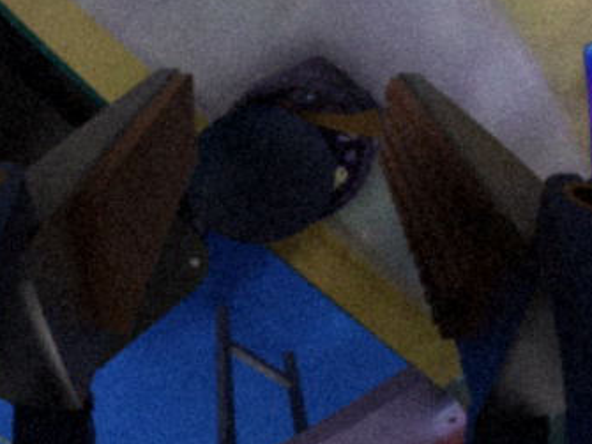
The distance from the point at [182, 253] to the dark blue disc at pixel [280, 160] is 48.9 centimeters.
In this photo, of the dark blue disc at pixel [280, 160] and the point at [439, 153], the more distant one is the dark blue disc at pixel [280, 160].
From the viewpoint of this photo, the point at [296, 427] is 104.1 centimeters away.
The depth of the point at [430, 384] is 41.4 centimeters.
